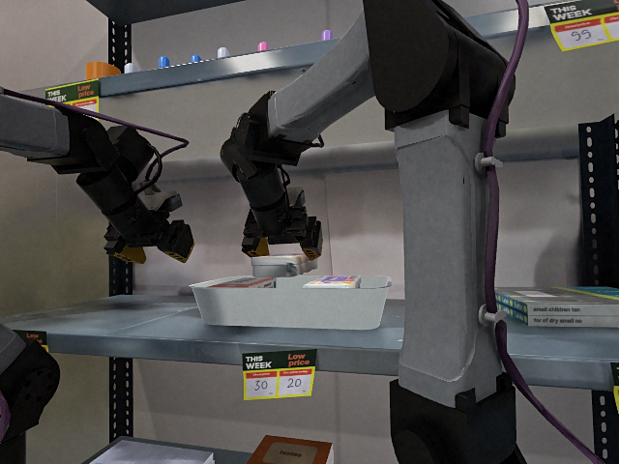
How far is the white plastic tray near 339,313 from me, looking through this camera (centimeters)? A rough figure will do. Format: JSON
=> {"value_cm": 51}
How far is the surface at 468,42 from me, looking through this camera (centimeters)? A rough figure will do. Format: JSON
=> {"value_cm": 23}
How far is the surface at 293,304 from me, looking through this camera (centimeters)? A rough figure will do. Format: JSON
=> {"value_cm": 52}
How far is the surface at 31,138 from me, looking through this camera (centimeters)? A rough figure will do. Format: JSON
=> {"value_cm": 38}
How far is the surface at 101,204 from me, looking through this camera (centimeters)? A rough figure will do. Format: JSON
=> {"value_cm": 50}
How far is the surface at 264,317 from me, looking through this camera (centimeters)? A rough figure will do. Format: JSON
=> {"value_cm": 54}
